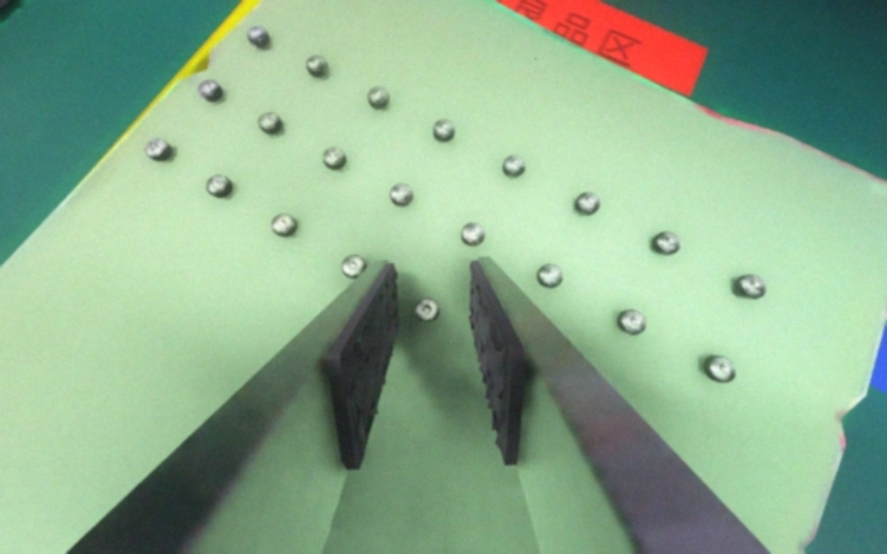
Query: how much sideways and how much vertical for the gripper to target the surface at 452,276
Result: 6 mm right, then 2 mm up
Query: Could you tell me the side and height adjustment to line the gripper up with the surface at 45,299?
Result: 141 mm left, then 6 mm down
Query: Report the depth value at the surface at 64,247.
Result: 109 mm
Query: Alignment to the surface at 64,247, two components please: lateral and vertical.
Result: 139 mm left, then 11 mm up
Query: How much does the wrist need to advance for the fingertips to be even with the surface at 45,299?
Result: 13 mm
